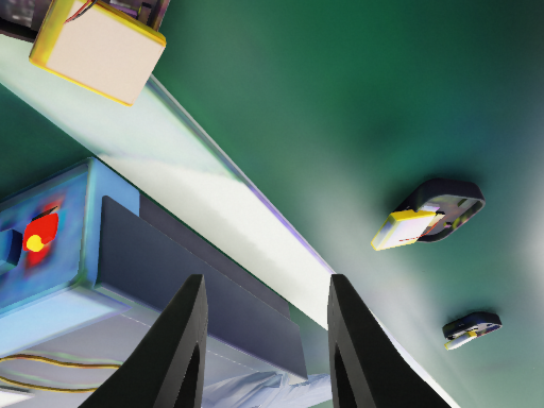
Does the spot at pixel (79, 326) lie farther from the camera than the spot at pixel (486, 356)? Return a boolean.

False

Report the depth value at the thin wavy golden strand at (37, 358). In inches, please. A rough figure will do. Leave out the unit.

9

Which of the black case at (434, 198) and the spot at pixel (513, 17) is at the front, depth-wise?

spot at pixel (513, 17)

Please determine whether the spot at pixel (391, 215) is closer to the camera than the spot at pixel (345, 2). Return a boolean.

False

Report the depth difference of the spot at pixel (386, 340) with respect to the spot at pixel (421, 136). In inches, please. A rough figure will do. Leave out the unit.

-6

